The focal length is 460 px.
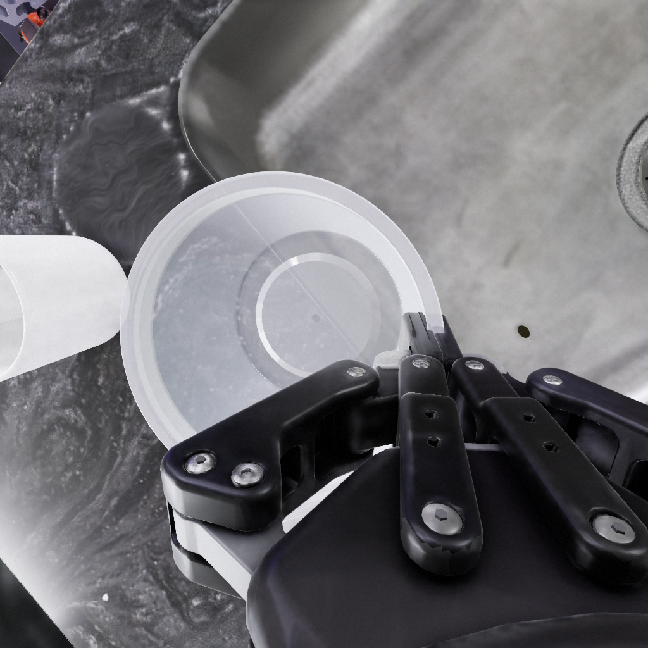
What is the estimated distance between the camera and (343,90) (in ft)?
1.266

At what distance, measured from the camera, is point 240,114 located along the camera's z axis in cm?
35.8

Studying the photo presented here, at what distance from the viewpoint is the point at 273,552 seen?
7.3 centimetres

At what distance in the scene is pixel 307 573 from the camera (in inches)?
2.70

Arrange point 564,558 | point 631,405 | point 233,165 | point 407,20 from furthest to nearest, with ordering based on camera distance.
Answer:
point 407,20
point 233,165
point 631,405
point 564,558

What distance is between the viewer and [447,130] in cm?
37.7

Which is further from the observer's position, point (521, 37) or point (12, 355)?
point (521, 37)

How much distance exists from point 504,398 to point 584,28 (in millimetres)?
372

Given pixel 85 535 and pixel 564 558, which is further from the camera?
pixel 85 535

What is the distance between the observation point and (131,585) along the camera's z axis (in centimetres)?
36.6

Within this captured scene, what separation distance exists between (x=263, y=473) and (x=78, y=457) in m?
0.329

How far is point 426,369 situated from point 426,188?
0.993ft

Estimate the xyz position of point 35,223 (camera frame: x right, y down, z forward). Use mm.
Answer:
(-202, -70, 321)

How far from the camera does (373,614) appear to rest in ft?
0.207

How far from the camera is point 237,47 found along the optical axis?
0.297 metres

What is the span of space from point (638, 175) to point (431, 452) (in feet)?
1.251

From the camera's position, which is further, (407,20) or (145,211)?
(407,20)

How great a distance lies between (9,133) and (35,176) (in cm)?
3.3

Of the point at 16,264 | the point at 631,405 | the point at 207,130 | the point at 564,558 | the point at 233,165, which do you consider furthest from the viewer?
the point at 233,165

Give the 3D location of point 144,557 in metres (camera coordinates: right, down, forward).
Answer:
(-0.139, 0.181, 0.357)

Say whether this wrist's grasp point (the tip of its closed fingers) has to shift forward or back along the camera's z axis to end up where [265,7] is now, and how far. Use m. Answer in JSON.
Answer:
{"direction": "forward", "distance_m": 0.113}

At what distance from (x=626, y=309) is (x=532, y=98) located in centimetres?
18.4

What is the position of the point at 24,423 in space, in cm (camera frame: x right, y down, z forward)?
(-23.4, 7.7, 35.8)

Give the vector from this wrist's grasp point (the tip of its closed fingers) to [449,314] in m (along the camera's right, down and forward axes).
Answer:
(0.075, -0.013, 0.233)

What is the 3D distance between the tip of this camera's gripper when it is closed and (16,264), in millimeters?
201

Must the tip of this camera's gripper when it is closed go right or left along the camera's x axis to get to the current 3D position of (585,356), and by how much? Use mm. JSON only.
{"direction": "right", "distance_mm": 183}

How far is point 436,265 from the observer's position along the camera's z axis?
0.398 meters
